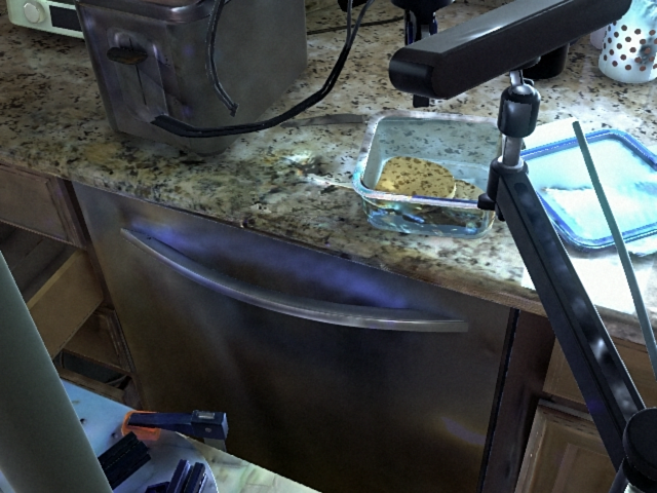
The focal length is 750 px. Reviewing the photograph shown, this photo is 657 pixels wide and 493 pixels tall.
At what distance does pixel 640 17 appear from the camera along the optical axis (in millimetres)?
973

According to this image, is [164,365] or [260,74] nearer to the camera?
[260,74]

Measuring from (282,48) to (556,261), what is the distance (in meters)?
0.63

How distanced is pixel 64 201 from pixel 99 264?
0.14 metres

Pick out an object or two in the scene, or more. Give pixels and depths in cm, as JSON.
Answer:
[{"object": "table knife", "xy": [312, 120], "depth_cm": 99.6}]

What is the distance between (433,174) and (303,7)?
1.064ft

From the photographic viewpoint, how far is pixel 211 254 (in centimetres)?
96.8

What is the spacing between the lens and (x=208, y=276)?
0.94m

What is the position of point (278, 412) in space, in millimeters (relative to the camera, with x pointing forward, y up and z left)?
(1167, -257, 77)

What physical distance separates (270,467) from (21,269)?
535 mm

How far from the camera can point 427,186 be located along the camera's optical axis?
840 millimetres

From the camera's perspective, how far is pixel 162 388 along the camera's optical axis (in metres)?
1.28

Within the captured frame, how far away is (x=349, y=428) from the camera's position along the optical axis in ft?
3.67

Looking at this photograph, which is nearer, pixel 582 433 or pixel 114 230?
pixel 582 433

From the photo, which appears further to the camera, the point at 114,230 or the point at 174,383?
the point at 174,383

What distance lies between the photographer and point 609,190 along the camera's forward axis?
868mm

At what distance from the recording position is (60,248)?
1.30 metres

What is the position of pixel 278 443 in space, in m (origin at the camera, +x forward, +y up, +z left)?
(1.234, -0.322, 0.082)
